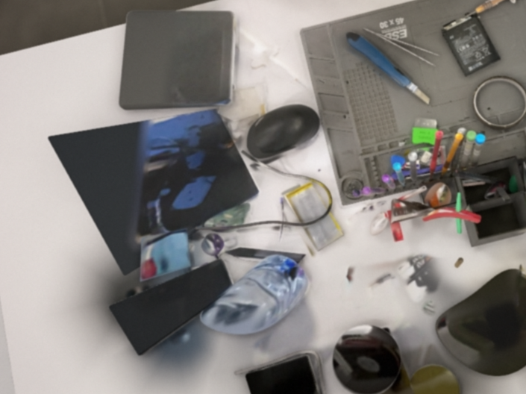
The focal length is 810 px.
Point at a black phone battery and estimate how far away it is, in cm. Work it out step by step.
Pixel: (476, 49)
Endpoints: (458, 20), (482, 68)
Size in pixels = sqrt((482 - 458)**2 + (68 - 20)**2) = 54 px
Actual size ~ 8.9 cm
Depth = focal length * actual size / size in pixels = 810 * 8.9 / 54 = 133.5 cm
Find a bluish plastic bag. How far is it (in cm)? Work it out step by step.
Pixel: (268, 295)
Endpoints: (223, 331), (299, 265)
Size in pixels = sqrt((299 - 223)**2 + (331 - 265)**2) = 101 px
Actual size ~ 15.1 cm
Depth = focal length * actual size / size in pixels = 810 * 15.1 / 101 = 121.1 cm
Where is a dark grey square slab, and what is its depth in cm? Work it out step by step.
Pixel: (195, 44)
Endpoints: (122, 60), (234, 60)
Size in pixels = 234 - 122 = 112 px
Actual size ~ 18.0 cm
Depth = focal length * actual size / size in pixels = 810 * 18.0 / 112 = 130.2 cm
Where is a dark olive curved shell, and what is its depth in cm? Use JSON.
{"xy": [509, 324], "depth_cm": 120.3}
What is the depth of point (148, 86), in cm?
128.4
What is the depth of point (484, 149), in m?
1.264
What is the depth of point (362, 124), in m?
1.281
